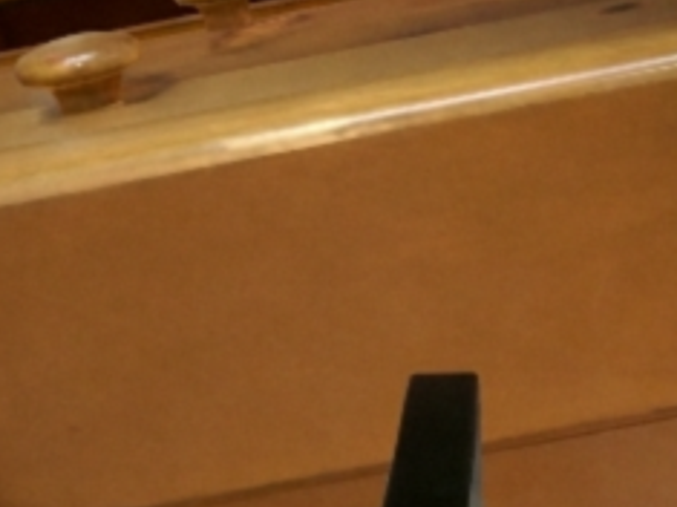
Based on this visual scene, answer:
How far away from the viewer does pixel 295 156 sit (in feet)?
1.155

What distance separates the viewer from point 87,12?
43.94 inches

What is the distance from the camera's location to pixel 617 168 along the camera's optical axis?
343 mm

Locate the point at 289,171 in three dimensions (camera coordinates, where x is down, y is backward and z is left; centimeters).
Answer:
(-1.8, -35.3, 1.0)

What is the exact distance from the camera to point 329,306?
1.191 ft

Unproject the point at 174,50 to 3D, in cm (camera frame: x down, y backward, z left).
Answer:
(-9.8, -78.7, 7.7)

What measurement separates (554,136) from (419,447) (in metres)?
0.210

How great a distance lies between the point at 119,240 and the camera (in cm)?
36.4

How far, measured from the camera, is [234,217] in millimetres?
359

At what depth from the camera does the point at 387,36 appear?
1.817ft

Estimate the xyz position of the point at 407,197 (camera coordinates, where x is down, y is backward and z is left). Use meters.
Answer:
(-0.013, -0.352, -0.016)

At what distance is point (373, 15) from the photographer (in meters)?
0.757

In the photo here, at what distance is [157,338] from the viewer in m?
0.371

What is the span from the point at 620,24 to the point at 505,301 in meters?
0.158
